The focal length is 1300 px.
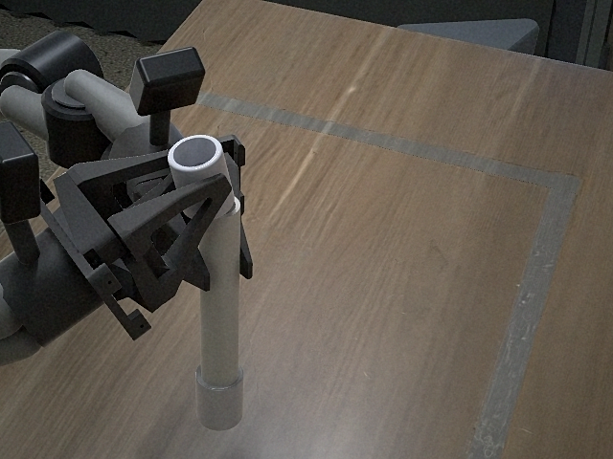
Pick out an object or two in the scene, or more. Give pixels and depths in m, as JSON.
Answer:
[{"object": "pipe", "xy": [221, 372], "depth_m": 0.883}, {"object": "white connector", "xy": [190, 162], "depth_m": 0.797}]

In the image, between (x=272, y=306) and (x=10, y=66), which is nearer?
(x=10, y=66)

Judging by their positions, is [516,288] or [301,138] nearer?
[516,288]

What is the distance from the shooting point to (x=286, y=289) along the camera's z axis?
3.658 feet

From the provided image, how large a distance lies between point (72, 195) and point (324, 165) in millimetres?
515

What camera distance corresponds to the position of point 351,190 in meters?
1.227

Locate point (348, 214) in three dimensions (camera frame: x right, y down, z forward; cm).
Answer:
(3.8, -1.4, 119.8)

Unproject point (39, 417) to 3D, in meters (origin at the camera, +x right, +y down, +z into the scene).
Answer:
(-0.204, 0.144, 0.990)

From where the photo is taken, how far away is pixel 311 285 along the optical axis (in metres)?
1.120

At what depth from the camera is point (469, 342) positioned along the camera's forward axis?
1.071m

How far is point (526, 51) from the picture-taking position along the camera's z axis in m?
2.585

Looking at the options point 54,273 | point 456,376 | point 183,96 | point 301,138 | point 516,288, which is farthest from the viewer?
point 301,138

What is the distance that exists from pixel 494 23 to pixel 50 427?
1794 millimetres

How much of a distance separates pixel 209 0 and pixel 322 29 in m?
0.143

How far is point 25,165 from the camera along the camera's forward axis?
69.0cm

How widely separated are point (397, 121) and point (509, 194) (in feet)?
0.504

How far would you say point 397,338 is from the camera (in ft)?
3.519

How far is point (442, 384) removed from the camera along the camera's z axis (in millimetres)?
1032
